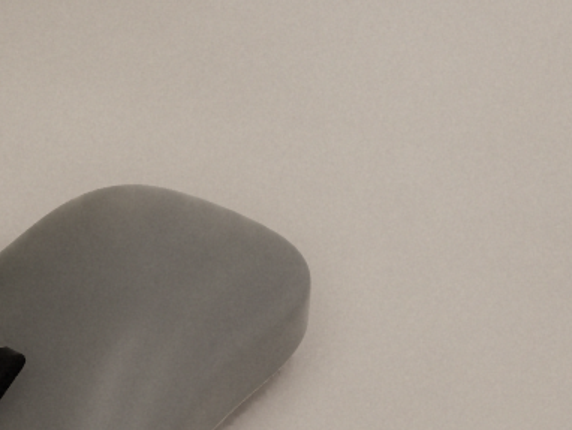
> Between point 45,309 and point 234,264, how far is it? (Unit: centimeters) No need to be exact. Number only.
4
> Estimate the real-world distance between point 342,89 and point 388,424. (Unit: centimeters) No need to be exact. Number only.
13
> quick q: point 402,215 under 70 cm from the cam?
Yes.
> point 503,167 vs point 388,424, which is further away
point 503,167
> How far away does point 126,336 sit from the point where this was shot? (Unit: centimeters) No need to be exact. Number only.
25
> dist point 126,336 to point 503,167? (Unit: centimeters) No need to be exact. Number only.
14
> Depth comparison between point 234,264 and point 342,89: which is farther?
point 342,89
